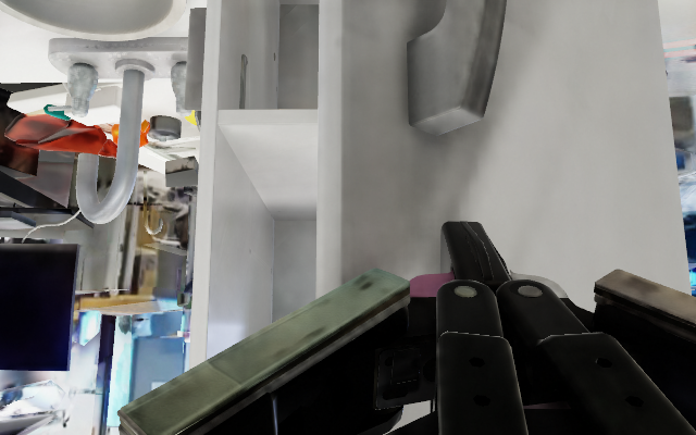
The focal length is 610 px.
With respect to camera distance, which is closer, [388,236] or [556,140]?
[388,236]

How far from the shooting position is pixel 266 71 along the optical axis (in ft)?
1.844

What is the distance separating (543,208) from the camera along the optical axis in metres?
0.224

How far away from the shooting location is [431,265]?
17.3 cm

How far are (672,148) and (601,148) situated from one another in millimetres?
94

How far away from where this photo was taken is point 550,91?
24.2 cm

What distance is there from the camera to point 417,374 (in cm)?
12.0

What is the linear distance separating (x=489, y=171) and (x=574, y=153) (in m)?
0.066

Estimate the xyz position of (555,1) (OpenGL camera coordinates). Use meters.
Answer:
(0.088, 0.091, -0.258)

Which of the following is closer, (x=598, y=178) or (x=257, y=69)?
(x=598, y=178)

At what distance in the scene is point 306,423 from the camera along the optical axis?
10.4 centimetres

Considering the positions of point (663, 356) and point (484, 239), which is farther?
point (484, 239)

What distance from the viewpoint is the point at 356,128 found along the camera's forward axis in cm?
16.0

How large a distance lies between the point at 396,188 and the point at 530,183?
0.242 feet

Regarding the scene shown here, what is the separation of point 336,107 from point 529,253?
94mm

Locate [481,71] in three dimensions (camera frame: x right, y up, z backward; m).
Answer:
(0.037, 0.040, -0.167)

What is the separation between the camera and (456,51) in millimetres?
168
